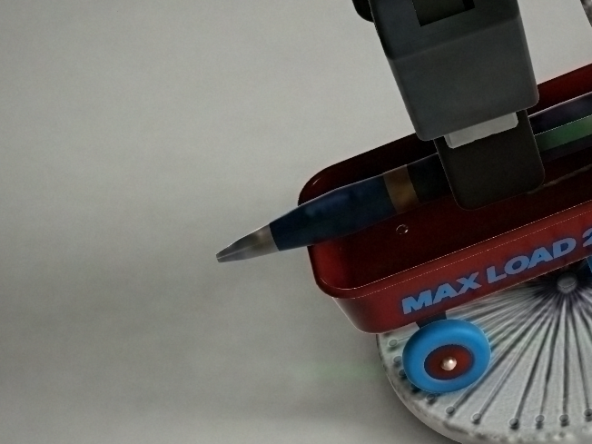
Q: I'd like to know which is nearer the camera: pixel column 265, row 241 or pixel column 95, row 183.
A: pixel column 265, row 241
Q: Find the distance between pixel column 366, row 261 and the camera. A rough figure will do.
A: about 22 inches
Q: Camera-wise, pixel column 211, row 54 or pixel column 342, row 194, which is closer?
A: pixel column 342, row 194
Q: Give me the range from the camera to pixel column 45, row 306. A rough figure will do.
A: about 25 inches
Q: Find the depth of pixel column 314, row 408. A rough figure will do.
A: about 23 inches
Q: How far is pixel column 95, row 183 away from pixel column 265, row 241? A rough figure will do.
A: about 6 inches
